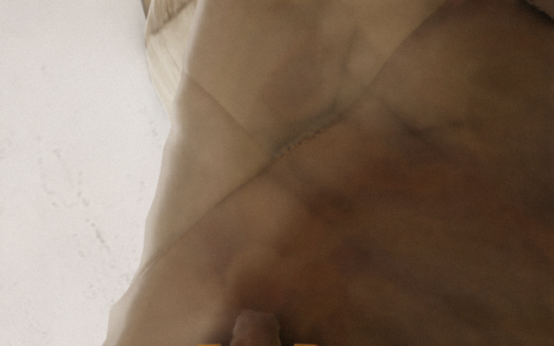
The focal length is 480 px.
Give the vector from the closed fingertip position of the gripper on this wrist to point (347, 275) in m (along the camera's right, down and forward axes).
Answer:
(0.020, -0.012, 0.021)

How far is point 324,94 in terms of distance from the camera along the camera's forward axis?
15.0 cm

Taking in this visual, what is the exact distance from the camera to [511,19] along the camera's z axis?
14.5cm

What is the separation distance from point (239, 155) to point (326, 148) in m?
0.02

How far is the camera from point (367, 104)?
145 mm

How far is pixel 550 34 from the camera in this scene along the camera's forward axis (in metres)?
0.14

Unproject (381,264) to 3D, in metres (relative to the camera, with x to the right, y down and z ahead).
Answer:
(0.025, 0.022, 0.114)

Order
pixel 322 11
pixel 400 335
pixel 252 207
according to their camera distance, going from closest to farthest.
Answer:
pixel 400 335 < pixel 252 207 < pixel 322 11

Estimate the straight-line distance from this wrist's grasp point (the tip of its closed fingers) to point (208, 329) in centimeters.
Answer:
1.6

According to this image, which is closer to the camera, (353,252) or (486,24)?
(353,252)

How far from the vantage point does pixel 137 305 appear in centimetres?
11.9

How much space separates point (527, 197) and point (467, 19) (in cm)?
5.6

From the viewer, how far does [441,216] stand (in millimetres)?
117

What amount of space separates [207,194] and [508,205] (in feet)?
0.26

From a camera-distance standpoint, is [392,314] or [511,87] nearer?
[392,314]

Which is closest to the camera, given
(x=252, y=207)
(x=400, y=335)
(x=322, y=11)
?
(x=400, y=335)

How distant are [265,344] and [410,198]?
0.06m

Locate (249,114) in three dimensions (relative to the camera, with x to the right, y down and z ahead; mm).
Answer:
(-8, -17, 141)

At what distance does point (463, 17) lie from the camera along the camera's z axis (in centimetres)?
14.4

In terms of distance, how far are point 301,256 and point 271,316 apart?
0.02 metres

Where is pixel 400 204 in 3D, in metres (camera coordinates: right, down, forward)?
(0.031, 0.008, 0.121)

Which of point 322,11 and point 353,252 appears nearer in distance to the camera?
point 353,252

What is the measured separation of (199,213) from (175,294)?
25 millimetres

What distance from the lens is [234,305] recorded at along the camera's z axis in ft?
0.34

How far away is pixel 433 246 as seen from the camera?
0.374ft

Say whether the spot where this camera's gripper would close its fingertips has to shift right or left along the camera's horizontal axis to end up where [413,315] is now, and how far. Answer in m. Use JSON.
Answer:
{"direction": "right", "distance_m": 0.034}
